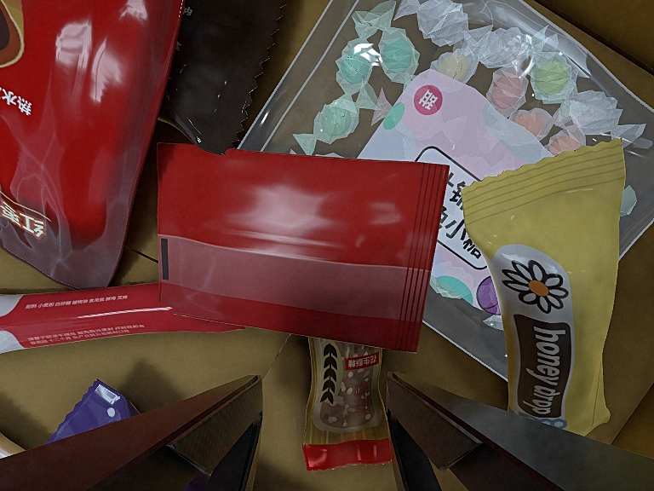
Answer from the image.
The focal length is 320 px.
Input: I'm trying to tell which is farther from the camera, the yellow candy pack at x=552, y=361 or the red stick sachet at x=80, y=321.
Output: red stick sachet
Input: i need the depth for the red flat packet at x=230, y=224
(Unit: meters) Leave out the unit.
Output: 0.091
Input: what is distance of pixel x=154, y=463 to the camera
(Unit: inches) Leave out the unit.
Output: 1.6
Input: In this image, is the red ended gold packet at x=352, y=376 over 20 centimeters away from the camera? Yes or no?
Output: no
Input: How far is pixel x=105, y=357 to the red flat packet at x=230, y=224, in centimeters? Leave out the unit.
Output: 7.5
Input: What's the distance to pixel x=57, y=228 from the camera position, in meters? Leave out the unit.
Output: 0.100
